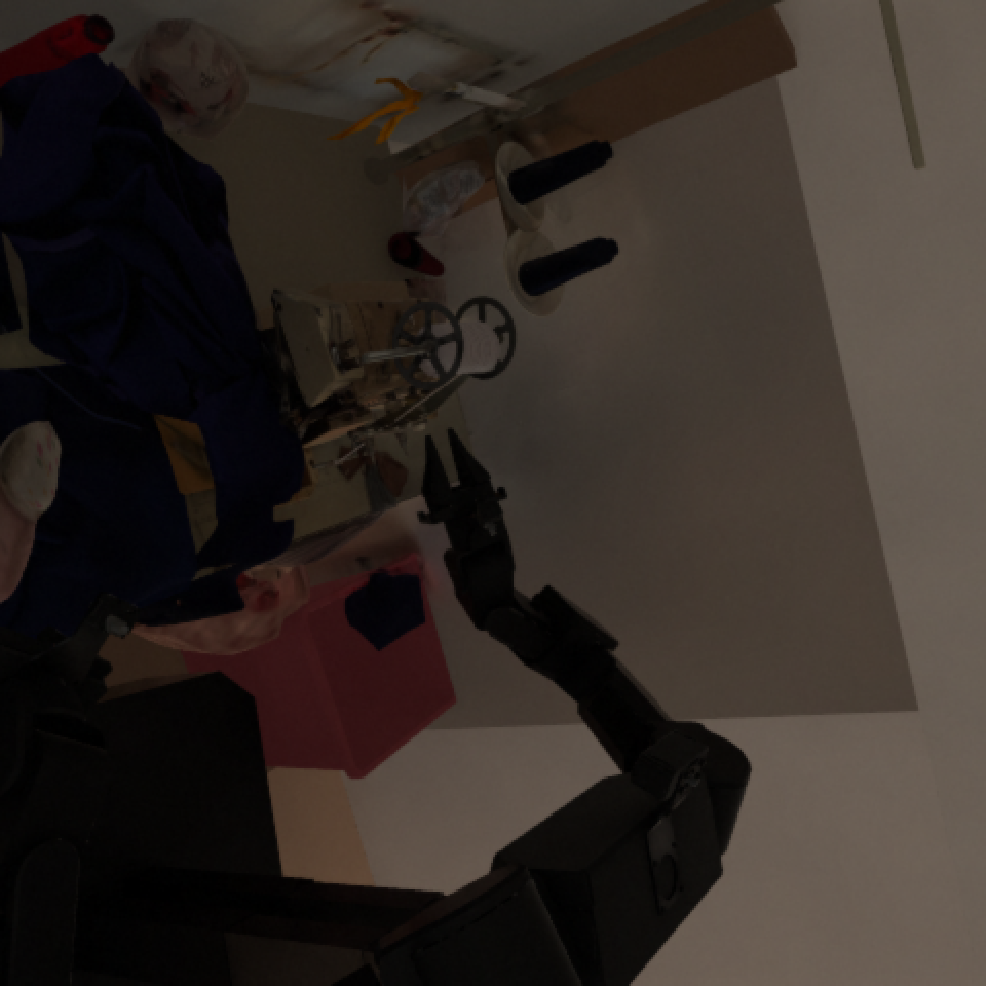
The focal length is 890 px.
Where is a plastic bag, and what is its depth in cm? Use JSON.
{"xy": [183, 87], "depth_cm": 95.9}
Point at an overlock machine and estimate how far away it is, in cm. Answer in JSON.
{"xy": [327, 356], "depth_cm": 91.8}
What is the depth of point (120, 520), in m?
0.876
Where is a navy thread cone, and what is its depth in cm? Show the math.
Location: (570, 261)
Edge pixels: (520, 282), (618, 249)
Apparent span = sqrt((618 - 520)^2 + (282 - 249)^2) = 103 px
Actual span ≈ 14.3 cm
Depth = focal length * actual span / apparent span = 890 * 14.3 / 103 = 123.6 cm
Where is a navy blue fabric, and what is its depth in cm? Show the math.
Location: (120, 233)
Edge pixels: (37, 73), (252, 566)
Apparent span = sqrt((252 - 37)^2 + (566 - 73)^2) = 538 px
Actual span ≈ 51.5 cm
Depth = focal length * actual span / apparent span = 890 * 51.5 / 538 = 85.2 cm
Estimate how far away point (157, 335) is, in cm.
87.3
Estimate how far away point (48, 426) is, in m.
0.823
